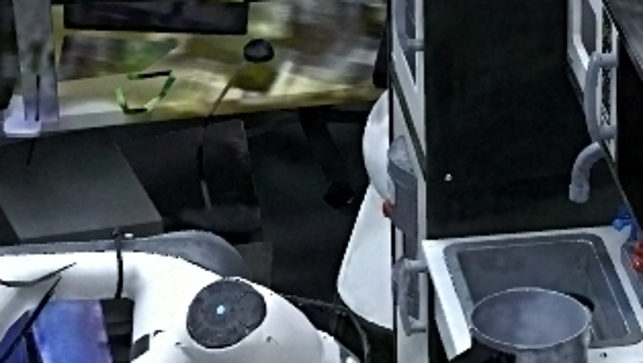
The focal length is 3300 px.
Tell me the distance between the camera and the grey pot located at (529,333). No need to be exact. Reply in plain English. Relative to the camera, the grey pot located at (529,333) sits at a depth of 3.4 metres.
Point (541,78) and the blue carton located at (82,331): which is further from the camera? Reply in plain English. Of point (541,78) and the blue carton located at (82,331), the more remote from the camera is the blue carton located at (82,331).
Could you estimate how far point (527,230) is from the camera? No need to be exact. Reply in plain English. In this image, the depth of point (527,230) is roughly 3.7 metres.
